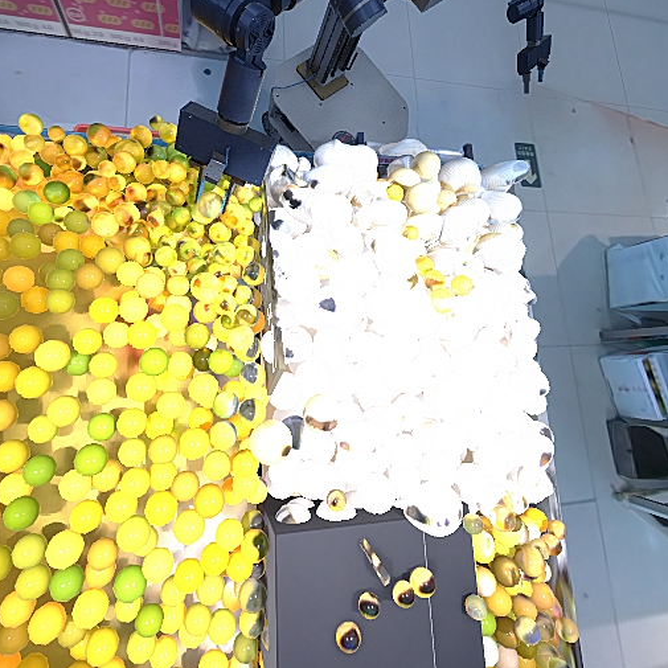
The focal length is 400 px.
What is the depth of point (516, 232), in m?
1.132
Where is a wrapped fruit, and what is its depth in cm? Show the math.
Position in the image: (392, 300)
Edges: (390, 283), (390, 325)
Size in the image = 325 - 283 = 42 px
Real size ≈ 8.8 cm
Depth = focal length · real size / size in the image = 400 · 8.8 / 42 = 83.8 cm
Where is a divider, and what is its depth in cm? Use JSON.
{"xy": [263, 226], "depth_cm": 93.3}
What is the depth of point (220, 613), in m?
0.775
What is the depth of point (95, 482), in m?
0.722
